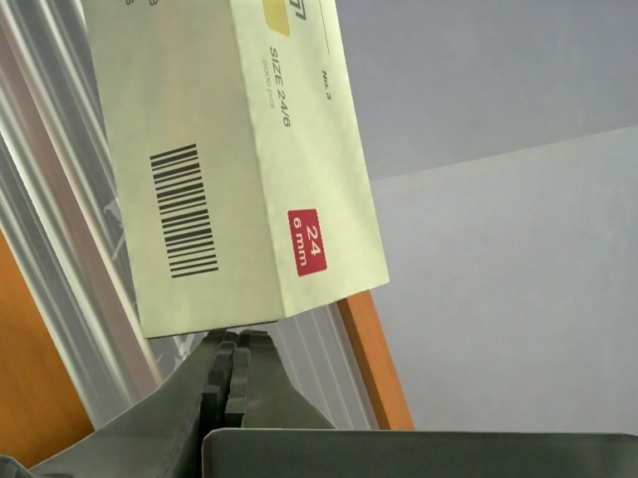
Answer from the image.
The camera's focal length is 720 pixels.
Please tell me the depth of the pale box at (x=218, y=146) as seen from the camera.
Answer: Around 13.0 centimeters.
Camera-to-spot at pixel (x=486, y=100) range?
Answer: Close to 49.4 centimeters.
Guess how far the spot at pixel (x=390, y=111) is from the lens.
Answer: About 51.7 centimeters.
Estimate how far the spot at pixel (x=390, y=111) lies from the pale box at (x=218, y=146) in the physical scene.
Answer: About 40.1 centimeters.
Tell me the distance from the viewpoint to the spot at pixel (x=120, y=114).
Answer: 14.0 centimeters from the camera.
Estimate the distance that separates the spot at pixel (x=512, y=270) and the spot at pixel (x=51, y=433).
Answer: ~35.4 centimeters
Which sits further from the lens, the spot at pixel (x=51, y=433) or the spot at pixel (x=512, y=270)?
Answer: The spot at pixel (x=512, y=270) lies farther out.
